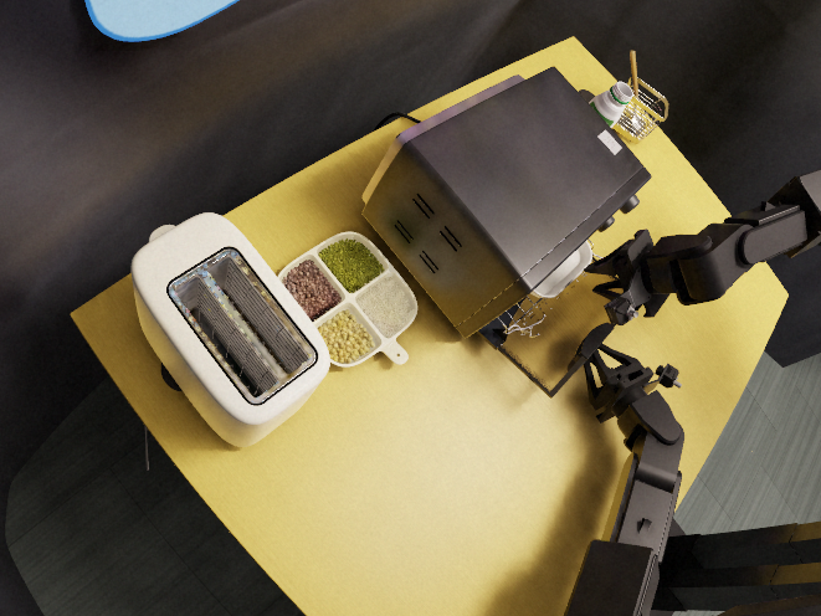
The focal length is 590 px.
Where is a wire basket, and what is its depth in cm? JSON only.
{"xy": [621, 126], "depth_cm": 112.6}
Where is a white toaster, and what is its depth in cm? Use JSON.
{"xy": [185, 297], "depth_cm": 60.8}
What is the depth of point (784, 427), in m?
2.11
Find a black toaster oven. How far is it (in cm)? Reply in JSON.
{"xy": [517, 159], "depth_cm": 73.0}
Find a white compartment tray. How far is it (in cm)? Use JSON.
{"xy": [350, 302], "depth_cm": 77.5}
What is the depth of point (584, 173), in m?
0.77
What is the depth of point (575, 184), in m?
0.75
